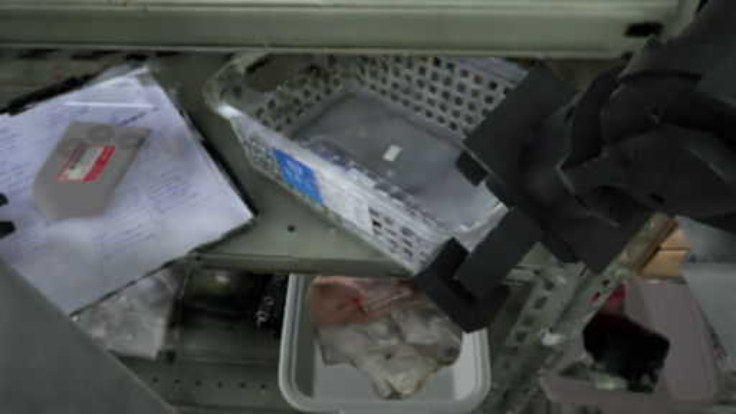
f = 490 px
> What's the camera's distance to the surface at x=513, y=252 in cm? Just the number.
24.6
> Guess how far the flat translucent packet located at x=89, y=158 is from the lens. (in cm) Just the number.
51.6
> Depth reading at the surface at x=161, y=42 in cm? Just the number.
27.8
